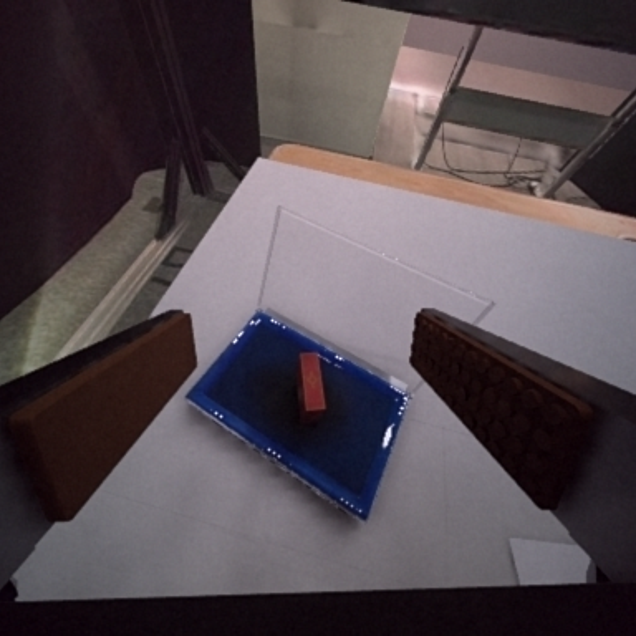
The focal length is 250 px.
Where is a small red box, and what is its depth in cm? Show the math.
Position in the image: (307, 376)
Edges: (307, 352), (313, 422)
Size in pixels = √((313 - 307)² + (422 - 352)²) = 70 px
Real size ≈ 4.2 cm
Distance from the camera = focal length × real size / size in pixels = 250 × 4.2 / 70 = 15.0 cm
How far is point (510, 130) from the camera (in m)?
1.200
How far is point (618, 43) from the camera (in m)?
0.773
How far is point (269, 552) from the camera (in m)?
0.145
